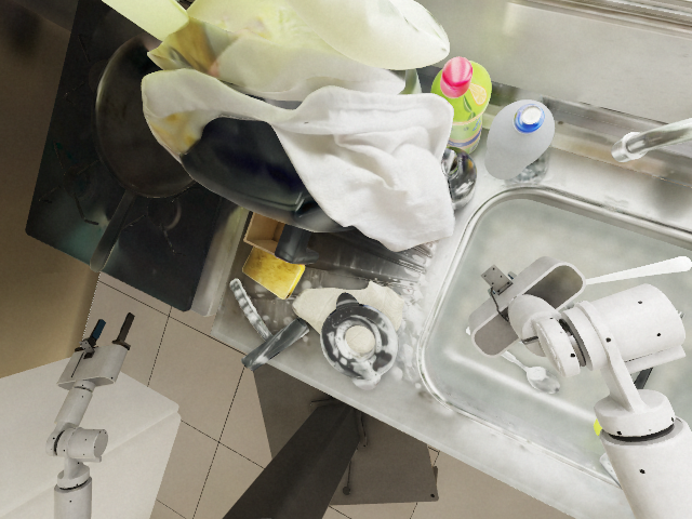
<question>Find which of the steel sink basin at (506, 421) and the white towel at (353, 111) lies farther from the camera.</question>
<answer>steel sink basin</answer>
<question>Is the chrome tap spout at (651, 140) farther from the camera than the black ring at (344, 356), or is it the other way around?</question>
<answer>black ring</answer>
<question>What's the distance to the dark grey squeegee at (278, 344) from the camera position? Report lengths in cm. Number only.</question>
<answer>71.0</answer>
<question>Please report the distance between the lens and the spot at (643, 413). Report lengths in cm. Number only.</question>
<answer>33.8</answer>
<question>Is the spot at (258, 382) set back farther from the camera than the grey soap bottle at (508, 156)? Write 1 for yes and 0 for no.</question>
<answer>1</answer>
